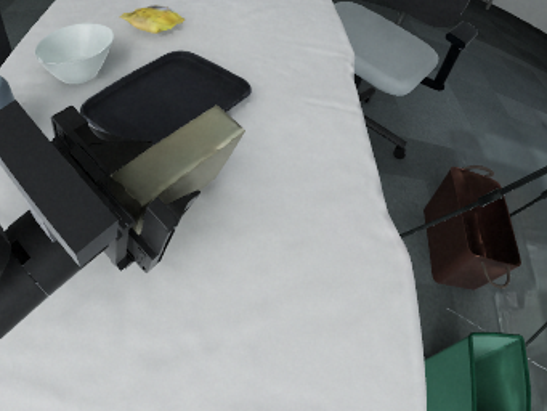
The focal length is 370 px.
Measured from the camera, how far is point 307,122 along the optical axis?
50.8 centimetres

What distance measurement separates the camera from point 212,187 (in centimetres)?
41.2

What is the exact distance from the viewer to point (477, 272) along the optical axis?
118.5cm

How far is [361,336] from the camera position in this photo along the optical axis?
0.349 metres

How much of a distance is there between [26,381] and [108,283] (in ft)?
0.406

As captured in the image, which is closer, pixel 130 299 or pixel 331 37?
pixel 130 299

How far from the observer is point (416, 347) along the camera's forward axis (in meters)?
0.353

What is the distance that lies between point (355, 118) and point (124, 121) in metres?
0.325

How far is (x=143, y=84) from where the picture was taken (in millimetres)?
488

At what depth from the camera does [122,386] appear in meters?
0.274

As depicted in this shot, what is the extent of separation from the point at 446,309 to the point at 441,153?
822 mm

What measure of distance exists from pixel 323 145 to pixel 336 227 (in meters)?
0.125

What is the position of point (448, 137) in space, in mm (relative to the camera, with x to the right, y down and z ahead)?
(938, -368, 1831)

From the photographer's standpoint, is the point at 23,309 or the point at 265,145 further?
the point at 265,145

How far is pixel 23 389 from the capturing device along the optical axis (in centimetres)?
24.4

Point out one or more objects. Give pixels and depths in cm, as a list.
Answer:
- pale green bowl (60, 50): 47.4 cm
- yellow snack packet (158, 18): 54.9 cm

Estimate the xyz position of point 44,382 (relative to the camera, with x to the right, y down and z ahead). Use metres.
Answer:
(-0.196, 0.155, 0.255)

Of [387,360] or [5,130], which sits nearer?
[5,130]
